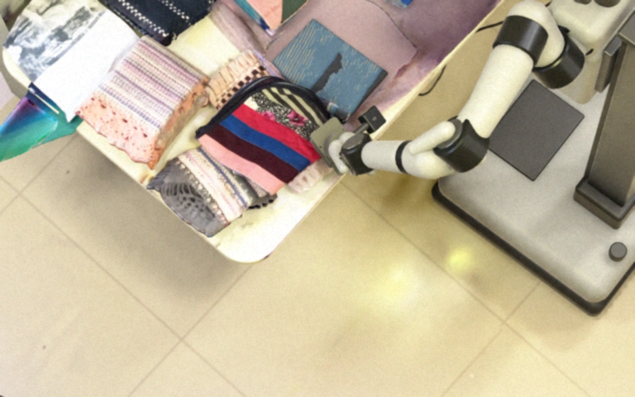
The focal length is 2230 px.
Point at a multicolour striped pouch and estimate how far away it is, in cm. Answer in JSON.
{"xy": [274, 131], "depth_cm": 452.4}
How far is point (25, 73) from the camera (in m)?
4.637
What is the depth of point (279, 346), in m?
5.225
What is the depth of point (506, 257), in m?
5.266
